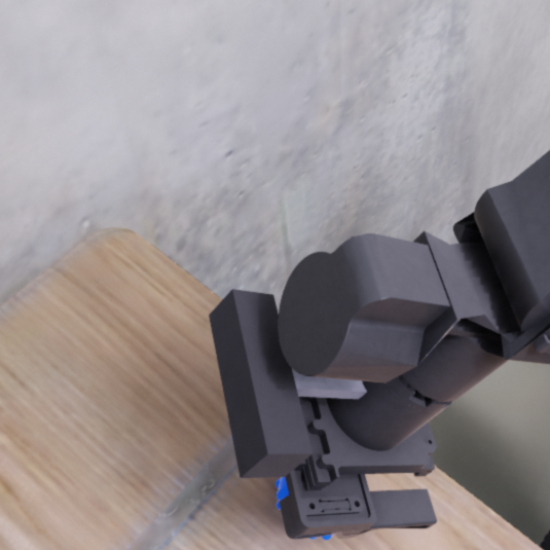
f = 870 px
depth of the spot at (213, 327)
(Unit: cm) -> ~46.8 centimeters.
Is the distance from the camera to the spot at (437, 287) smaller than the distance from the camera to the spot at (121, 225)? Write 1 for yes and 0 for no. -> 1
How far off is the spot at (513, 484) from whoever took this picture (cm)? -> ~150.2 centimeters.
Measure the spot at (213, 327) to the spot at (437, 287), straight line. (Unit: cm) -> ~13.0 centimeters.
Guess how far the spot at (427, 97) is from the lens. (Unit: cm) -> ~110.1 centimeters.
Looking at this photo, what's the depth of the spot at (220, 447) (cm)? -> ~66.0 centimeters.
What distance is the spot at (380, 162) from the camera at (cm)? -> ~111.5 centimeters.
